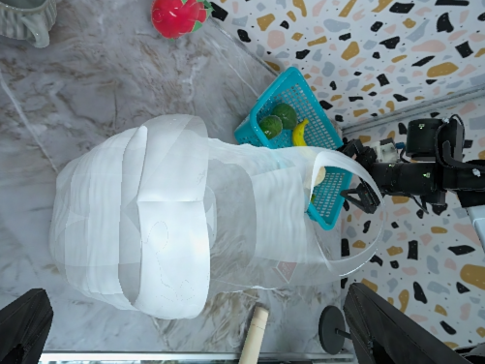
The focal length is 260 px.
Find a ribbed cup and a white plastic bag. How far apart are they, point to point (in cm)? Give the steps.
Ribbed cup: pixel (4, 0), depth ≈ 39.2 cm
White plastic bag: pixel (185, 201), depth ≈ 13.7 cm
Offset across the image ≈ 39.6 cm
Depth offset = 39.2 - 13.7 = 25.5 cm
Total distance = √(offset across the image² + depth offset²) = √(39.6² + 25.5²) = 47.1 cm
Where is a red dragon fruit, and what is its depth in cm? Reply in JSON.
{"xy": [187, 4], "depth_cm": 50.2}
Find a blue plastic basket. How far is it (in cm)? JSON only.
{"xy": [252, 124], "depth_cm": 52.9}
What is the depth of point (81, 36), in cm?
45.9
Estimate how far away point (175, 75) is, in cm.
56.6
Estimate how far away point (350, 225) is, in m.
0.902
